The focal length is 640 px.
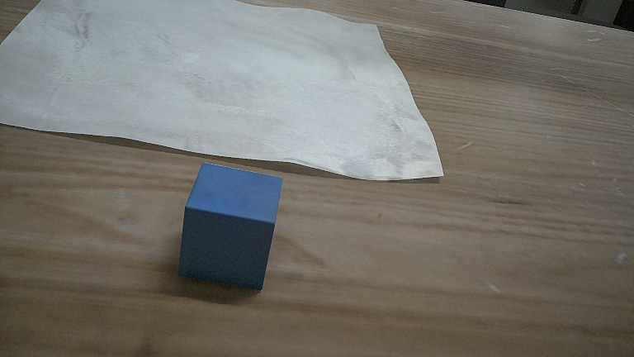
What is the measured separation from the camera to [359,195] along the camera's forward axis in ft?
0.82

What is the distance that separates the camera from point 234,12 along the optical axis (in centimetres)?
40.6

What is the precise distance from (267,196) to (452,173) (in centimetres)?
11.8

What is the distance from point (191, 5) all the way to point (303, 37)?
7.5cm

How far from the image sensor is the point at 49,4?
356 millimetres

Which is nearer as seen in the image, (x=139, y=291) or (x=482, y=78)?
(x=139, y=291)

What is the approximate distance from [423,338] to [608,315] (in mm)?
72

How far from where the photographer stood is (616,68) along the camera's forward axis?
473mm

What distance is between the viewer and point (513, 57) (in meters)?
0.45

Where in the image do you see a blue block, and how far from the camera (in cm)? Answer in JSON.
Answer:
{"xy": [224, 223], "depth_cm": 17.9}

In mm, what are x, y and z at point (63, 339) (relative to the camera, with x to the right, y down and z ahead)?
(-64, 41, 162)

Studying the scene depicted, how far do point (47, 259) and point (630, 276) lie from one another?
0.20 metres

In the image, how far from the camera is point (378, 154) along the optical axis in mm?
280

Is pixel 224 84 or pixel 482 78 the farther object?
pixel 482 78

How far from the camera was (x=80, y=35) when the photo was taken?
0.33 m

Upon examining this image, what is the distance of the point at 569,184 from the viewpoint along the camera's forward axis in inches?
11.56

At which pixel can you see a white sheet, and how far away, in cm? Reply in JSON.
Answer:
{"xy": [83, 78], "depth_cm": 28.6}

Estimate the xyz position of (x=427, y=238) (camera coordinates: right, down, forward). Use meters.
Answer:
(0.040, 0.022, 0.233)
